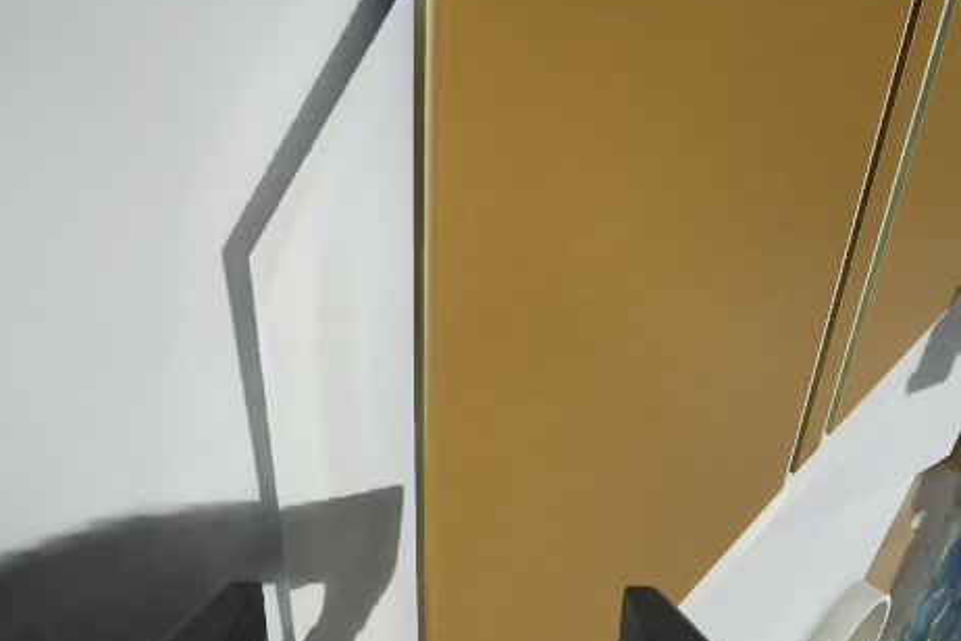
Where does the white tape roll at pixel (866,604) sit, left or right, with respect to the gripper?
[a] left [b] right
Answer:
b
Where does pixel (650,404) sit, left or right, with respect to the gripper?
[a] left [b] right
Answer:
b
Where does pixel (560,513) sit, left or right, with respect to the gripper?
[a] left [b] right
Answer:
b
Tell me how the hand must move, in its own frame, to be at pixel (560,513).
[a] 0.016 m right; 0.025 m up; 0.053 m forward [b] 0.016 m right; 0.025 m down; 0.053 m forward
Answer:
b
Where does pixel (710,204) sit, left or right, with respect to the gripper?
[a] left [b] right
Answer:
b
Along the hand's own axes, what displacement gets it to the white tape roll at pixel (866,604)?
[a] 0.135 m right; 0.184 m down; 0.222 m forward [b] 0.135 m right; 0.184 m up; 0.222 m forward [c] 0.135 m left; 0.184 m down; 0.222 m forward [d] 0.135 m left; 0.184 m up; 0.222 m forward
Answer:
a
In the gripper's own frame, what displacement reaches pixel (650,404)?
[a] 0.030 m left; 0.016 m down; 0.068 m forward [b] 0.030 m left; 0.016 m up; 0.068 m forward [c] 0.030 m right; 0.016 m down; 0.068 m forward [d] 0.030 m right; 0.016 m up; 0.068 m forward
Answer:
c
